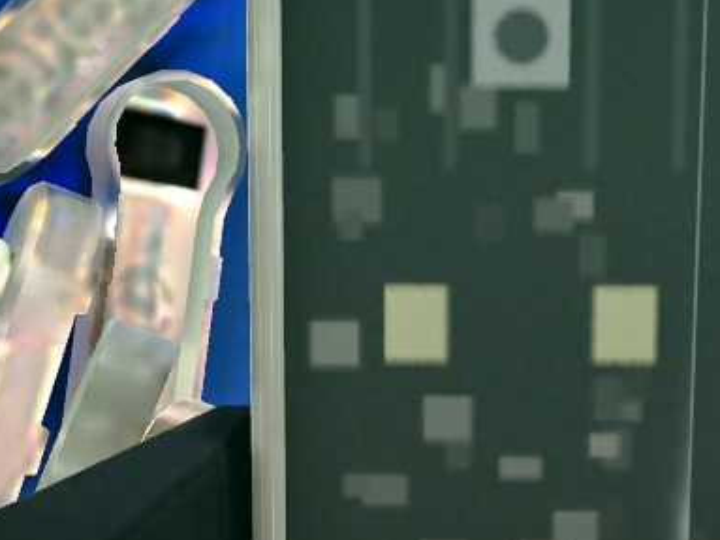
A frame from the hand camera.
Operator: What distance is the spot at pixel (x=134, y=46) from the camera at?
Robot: 21.1 cm
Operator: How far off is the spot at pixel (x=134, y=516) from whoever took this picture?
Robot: 7.2 cm
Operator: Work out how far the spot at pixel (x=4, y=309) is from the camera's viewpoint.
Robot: 19.4 cm
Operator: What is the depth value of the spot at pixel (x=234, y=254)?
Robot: 21.7 cm
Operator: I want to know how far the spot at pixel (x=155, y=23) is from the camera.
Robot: 21.3 cm
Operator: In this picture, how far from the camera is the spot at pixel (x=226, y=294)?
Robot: 21.6 cm
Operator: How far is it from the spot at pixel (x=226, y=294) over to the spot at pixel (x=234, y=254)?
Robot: 0.5 cm
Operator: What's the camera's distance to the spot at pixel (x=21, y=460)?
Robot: 19.2 cm
